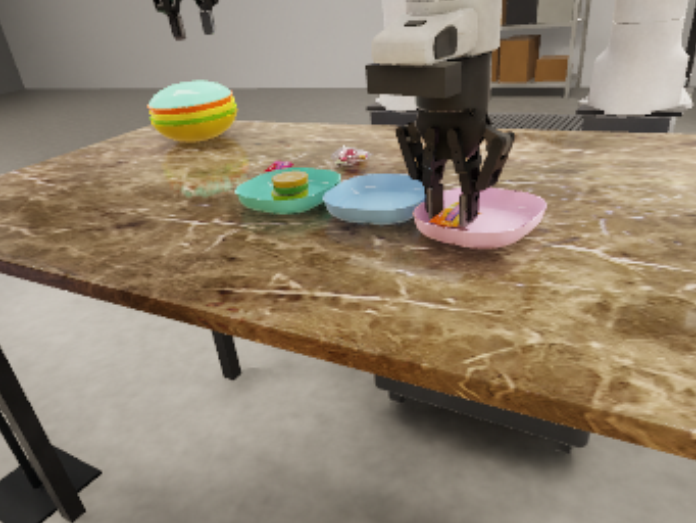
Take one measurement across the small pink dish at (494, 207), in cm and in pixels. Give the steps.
Physical span: about 14.4 cm
Opposite edges: (424, 233), (546, 206)
Span in pixels = sqrt((546 - 424)^2 + (233 - 206)^2) = 125 px
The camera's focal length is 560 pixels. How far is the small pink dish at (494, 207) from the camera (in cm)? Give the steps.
Depth = focal length * physical span / span in pixels = 560 * 14.4 / 125 = 64.5 cm
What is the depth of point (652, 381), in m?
0.39
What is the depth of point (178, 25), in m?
0.95
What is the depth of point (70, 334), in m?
2.04
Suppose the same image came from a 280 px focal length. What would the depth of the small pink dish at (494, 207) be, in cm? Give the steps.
Depth = focal length * physical span / span in pixels = 280 * 14.4 / 125 = 32.3 cm
